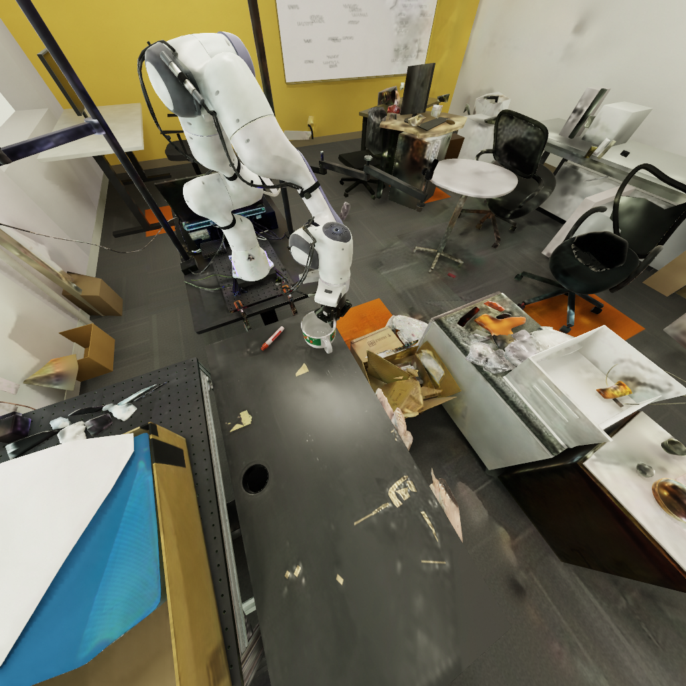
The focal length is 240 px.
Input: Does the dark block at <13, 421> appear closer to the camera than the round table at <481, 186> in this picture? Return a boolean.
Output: True
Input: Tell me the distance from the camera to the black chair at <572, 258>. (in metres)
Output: About 1.724 meters
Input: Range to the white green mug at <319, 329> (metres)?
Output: About 0.899 meters
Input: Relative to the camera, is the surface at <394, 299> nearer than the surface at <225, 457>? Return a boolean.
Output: False
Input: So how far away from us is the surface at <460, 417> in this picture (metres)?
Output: About 1.365 meters
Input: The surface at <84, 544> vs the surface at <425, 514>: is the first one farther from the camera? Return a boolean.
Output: False
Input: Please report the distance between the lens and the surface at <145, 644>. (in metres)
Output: About 0.442 meters
